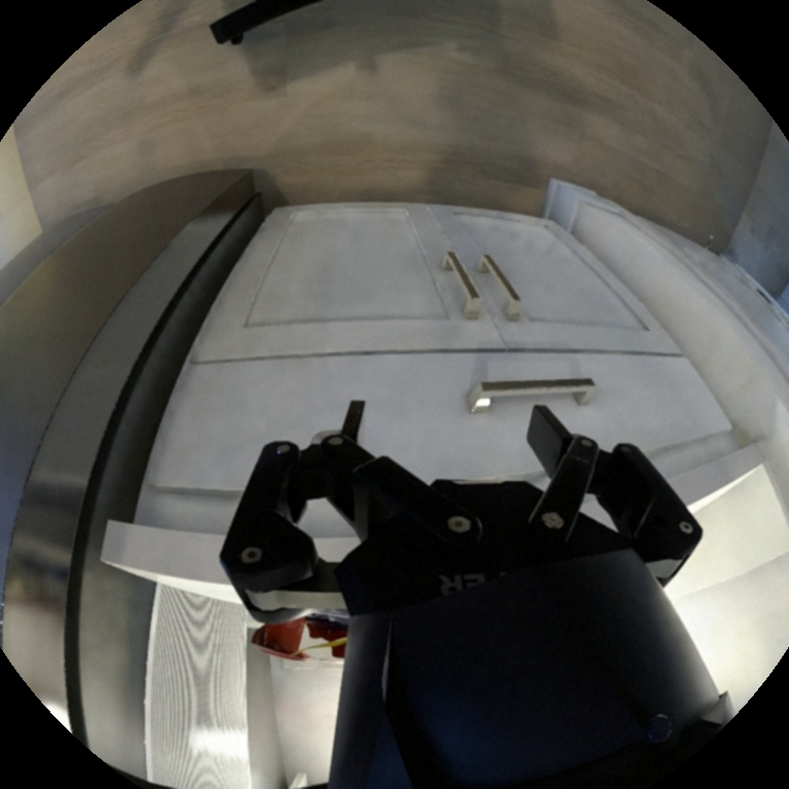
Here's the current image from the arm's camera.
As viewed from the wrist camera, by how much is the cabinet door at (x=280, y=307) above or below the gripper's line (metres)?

0.022 m up in the wrist view.

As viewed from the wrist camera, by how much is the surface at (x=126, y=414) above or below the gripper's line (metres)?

0.047 m down in the wrist view.

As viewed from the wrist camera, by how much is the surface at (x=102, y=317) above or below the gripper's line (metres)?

0.058 m up in the wrist view.

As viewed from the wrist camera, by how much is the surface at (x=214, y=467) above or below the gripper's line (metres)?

0.084 m down in the wrist view.

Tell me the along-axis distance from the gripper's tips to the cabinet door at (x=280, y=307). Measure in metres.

Something like 0.271 m.

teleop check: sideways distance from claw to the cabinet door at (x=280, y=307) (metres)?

Just about 0.188 m to the left.

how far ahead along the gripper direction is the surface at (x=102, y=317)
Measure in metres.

Still 0.077 m.

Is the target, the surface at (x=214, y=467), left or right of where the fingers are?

I'm going with left.

